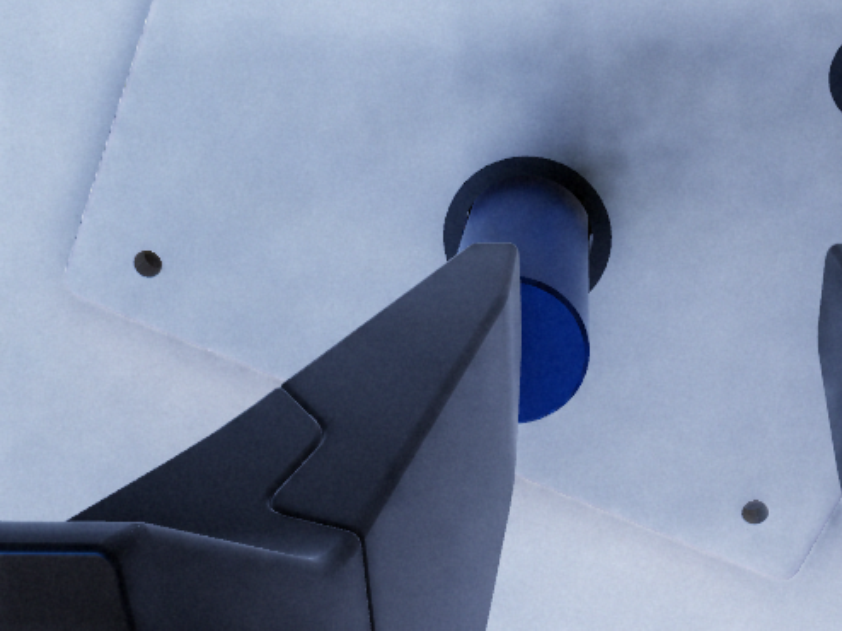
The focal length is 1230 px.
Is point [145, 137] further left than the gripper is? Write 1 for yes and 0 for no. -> 1
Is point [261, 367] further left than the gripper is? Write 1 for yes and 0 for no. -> 1
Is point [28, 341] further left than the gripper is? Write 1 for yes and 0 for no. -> 1
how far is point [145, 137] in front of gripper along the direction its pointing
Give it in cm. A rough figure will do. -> 5 centimetres
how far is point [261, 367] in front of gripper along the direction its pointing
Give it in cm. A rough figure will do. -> 5 centimetres
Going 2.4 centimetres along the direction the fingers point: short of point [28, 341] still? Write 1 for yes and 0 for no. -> 1
